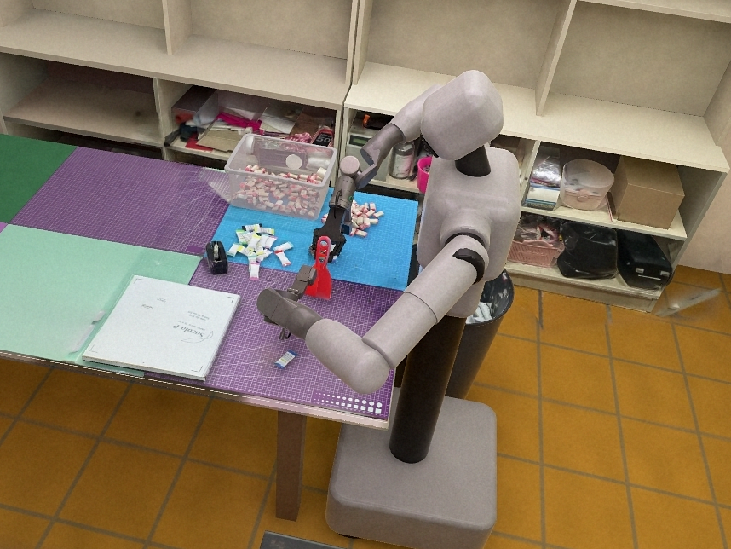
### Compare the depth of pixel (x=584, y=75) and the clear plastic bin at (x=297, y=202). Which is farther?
Pixel (x=584, y=75) is further away.

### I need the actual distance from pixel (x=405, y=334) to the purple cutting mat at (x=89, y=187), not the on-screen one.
136 cm or so.

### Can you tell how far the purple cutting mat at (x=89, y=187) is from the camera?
Approximately 211 cm.

